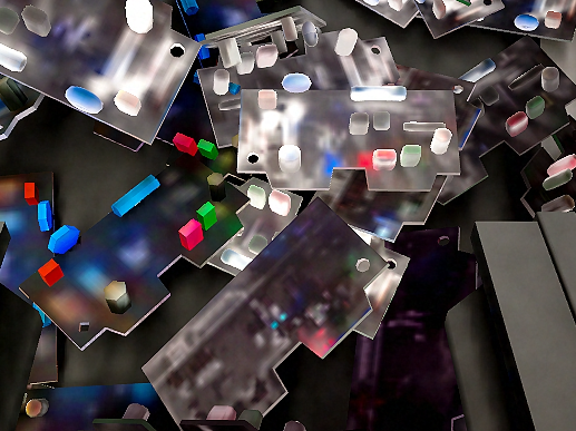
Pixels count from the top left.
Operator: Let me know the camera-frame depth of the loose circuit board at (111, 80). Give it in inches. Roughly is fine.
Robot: 8 in
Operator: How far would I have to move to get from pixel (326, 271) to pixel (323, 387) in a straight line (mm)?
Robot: 73 mm
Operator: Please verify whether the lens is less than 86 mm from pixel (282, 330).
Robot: no
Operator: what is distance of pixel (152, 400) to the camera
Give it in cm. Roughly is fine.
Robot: 23 cm
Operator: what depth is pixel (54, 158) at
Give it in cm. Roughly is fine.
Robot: 27 cm
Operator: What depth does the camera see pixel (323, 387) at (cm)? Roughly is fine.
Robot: 26 cm
